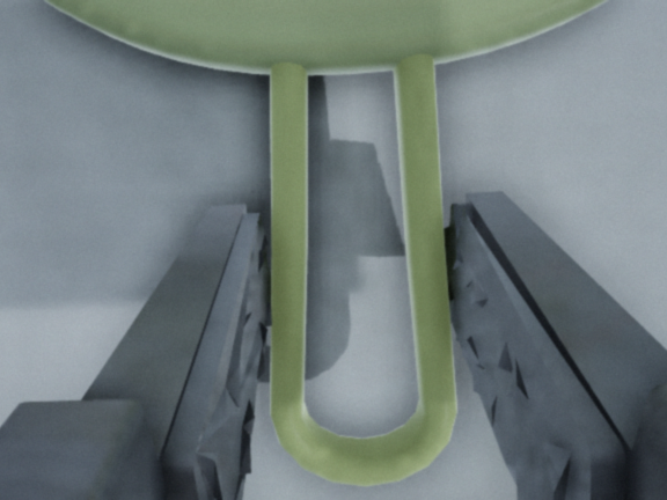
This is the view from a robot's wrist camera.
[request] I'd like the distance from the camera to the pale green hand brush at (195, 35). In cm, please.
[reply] Roughly 5.8 cm from the viewpoint.
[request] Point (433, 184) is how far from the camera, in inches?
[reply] 2.4 in or so.
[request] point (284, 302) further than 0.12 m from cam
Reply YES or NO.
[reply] NO.
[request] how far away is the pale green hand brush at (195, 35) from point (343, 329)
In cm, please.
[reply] Just about 4.9 cm.
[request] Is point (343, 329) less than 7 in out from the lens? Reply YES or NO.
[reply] YES.
